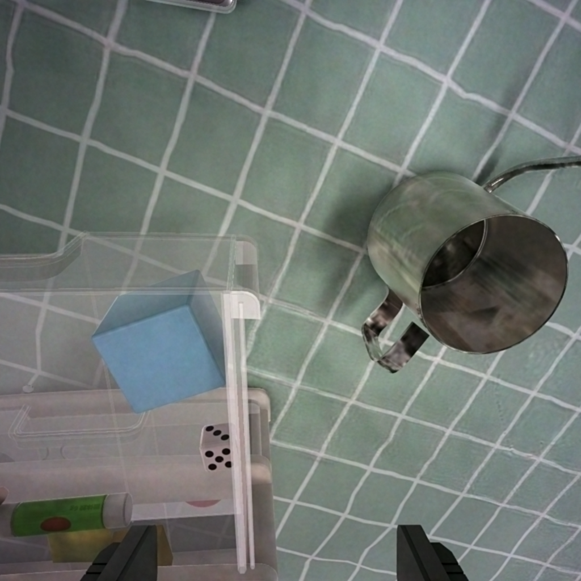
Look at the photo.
depth from camera for the spot at 543,229
around 0.193 meters
The metal pitcher at 466,288 to the spot at 481,238, how far?
around 0.031 meters
Looking at this photo, is the metal pitcher at 466,288 farther from the camera than the spot at 502,310? Write 1 for yes and 0 for no.
1
Can you measure the spot at 502,310 to the spot at 215,445?
around 0.150 meters
Tell me the distance from the viewpoint to the spot at 215,445.
around 0.203 meters
